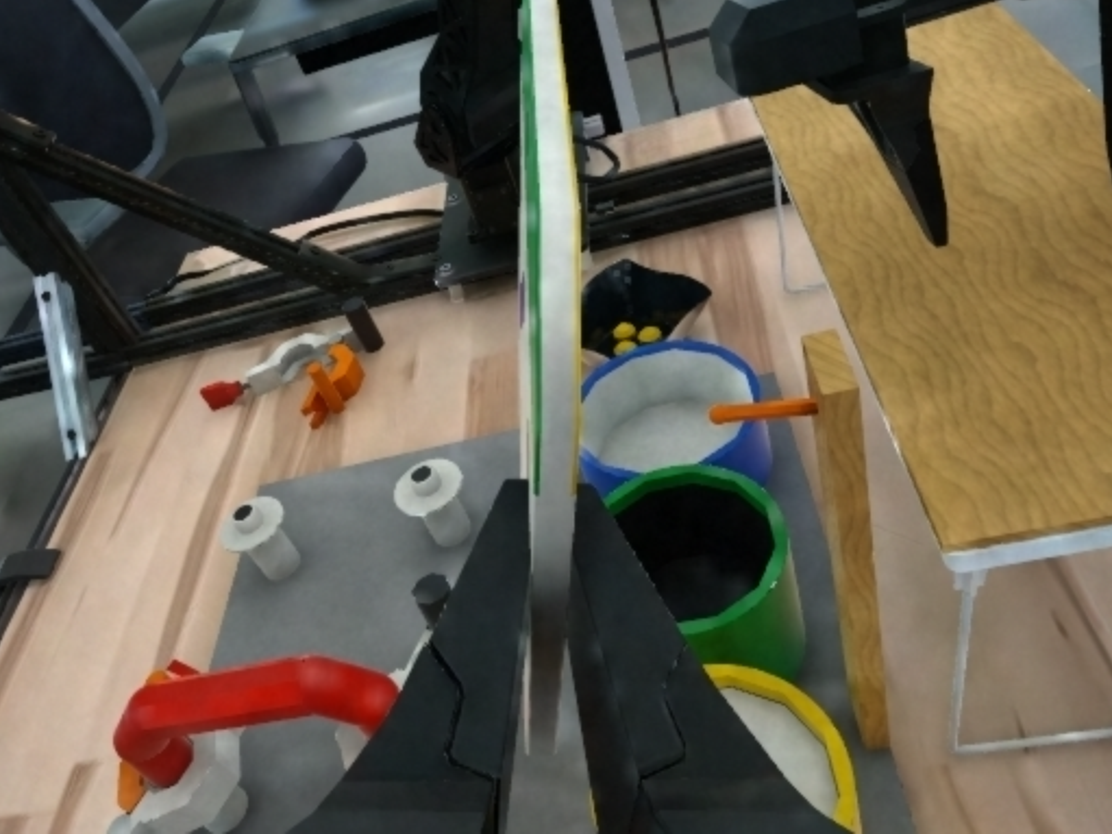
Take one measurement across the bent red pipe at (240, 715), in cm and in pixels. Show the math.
True span ≈ 12.7 cm
Endpoints: (113, 748), (391, 677)
Apparent span = √((391 - 113)² + (748 - 677)²) = 287 px
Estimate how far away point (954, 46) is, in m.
0.483
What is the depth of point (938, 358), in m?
0.336
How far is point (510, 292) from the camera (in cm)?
73.2
